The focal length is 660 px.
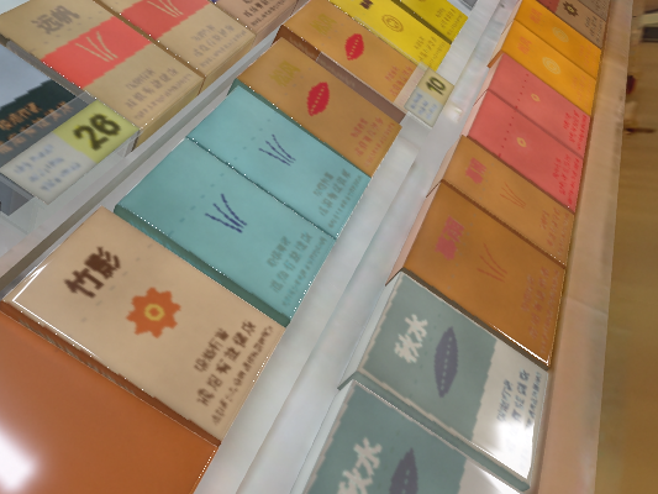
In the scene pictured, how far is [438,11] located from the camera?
0.48 meters

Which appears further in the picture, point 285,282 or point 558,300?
point 558,300

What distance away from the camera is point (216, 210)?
10.79 inches

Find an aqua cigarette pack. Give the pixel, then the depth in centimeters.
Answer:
[272,147], 31.2 centimeters

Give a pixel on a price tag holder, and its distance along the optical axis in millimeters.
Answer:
(38, 189), 236 millimeters

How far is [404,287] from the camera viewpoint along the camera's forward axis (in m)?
0.30

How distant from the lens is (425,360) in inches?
11.08

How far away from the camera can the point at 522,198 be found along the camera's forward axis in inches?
15.34

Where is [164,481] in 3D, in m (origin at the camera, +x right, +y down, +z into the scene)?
(-0.050, 0.072, 0.203)

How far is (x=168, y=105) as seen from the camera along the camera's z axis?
0.970ft

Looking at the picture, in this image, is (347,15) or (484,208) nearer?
(484,208)

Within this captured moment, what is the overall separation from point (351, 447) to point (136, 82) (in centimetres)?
18.2

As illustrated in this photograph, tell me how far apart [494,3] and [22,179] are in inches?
17.71

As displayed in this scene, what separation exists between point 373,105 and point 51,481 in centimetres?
25.5

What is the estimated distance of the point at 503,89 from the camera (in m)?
0.46

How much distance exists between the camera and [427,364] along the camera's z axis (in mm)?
280

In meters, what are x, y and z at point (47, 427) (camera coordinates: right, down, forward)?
(-0.083, 0.053, 0.197)

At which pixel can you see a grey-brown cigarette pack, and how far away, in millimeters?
(594, 26), 619 millimeters

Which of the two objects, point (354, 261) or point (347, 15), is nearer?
point (354, 261)

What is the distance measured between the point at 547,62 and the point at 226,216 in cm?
35.5
